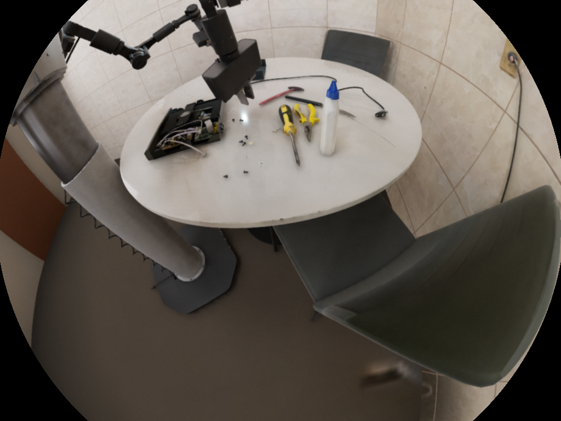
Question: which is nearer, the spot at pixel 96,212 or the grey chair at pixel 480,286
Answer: The grey chair at pixel 480,286.

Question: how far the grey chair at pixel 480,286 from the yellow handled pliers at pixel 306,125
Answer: 421mm.

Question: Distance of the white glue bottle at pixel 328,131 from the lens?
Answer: 311mm.

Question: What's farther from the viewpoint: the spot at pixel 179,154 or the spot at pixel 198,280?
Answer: The spot at pixel 198,280.

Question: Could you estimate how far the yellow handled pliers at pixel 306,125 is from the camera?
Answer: 402mm.

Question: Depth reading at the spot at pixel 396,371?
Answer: 619mm.

